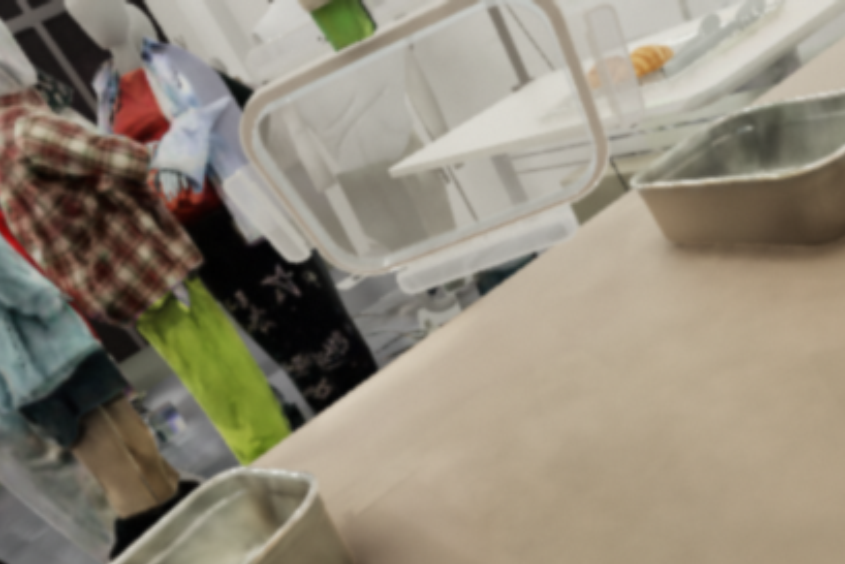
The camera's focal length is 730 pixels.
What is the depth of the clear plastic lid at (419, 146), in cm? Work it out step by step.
Physical size ≈ 20.4 cm
Edges: (242, 146), (609, 146)
Size in pixels = 609 - 242 = 367 px
Depth = focal length * physical size / size in pixels = 730 * 20.4 / 367 = 40.6 cm
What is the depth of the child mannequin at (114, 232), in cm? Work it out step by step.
Physical size ≈ 38.8 cm
Edges: (43, 270), (165, 206)
Size in pixels = sqrt((165 - 43)^2 + (270 - 206)^2) = 138 px
Depth = focal length * physical size / size in pixels = 730 * 38.8 / 138 = 205.2 cm
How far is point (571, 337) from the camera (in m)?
0.518
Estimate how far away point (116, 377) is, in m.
2.051
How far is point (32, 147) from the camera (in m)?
1.933
